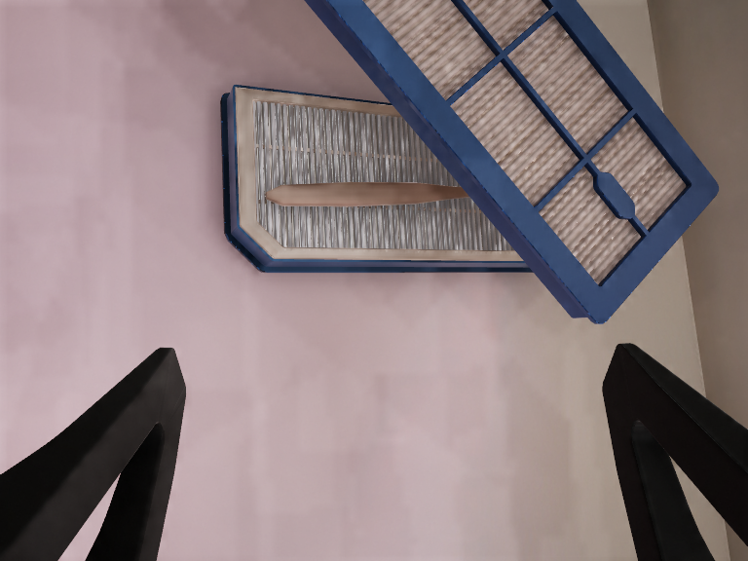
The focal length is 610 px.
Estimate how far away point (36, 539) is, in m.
0.077
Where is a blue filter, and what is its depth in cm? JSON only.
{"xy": [594, 154], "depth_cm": 24.3}
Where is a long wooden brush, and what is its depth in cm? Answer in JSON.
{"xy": [285, 195], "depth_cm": 27.0}
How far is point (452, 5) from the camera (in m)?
0.236
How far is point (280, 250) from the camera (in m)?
0.275
